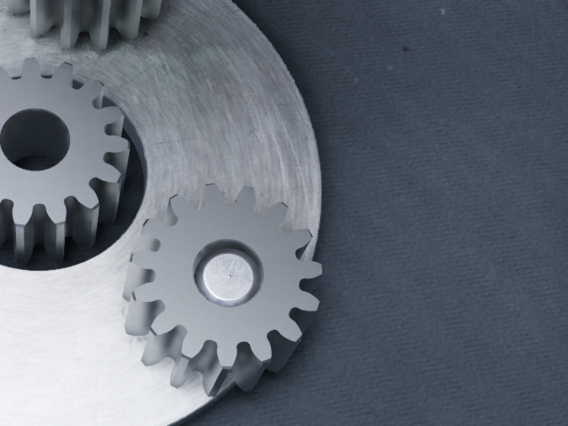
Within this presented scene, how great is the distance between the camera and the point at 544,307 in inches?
12.48

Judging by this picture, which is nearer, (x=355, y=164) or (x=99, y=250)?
(x=99, y=250)

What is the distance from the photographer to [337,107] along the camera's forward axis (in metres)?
0.328

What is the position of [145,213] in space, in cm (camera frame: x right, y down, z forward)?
(-3.3, 0.0, 29.8)

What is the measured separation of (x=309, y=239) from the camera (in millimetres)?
275

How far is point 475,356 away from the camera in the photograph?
308 mm

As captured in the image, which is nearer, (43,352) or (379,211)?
(43,352)

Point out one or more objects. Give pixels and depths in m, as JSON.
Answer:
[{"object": "silver gear", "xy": [41, 216], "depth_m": 0.283}]

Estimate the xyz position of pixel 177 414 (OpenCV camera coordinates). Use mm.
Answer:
(-24, 45, 281)

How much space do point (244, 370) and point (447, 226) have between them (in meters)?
0.075

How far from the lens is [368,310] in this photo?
30.8 cm

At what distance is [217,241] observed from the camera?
0.272m

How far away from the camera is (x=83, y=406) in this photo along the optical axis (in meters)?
0.278

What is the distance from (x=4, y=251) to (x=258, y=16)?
93mm

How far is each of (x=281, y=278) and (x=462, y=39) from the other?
10.7 centimetres

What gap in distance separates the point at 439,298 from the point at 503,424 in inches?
1.37

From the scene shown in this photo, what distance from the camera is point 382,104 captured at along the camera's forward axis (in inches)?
13.01

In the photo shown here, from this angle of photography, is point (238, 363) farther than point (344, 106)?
No
